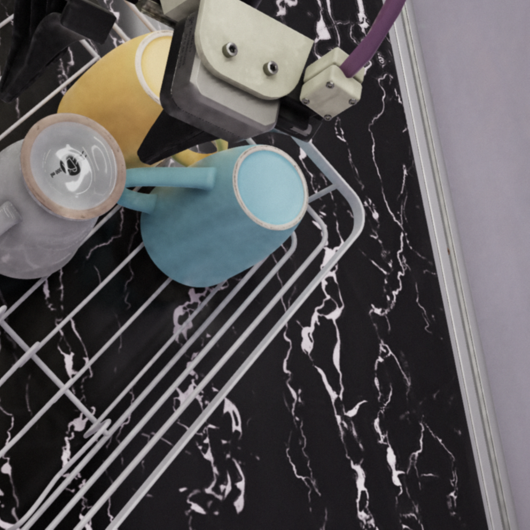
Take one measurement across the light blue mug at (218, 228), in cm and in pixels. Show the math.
True span ~ 8.6 cm
Edge pixels: (204, 157), (228, 278)
Apparent span = sqrt((228 - 204)**2 + (278 - 157)**2) = 123 px
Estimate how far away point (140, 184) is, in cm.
65.5
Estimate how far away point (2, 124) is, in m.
0.710
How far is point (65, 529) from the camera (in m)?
0.646
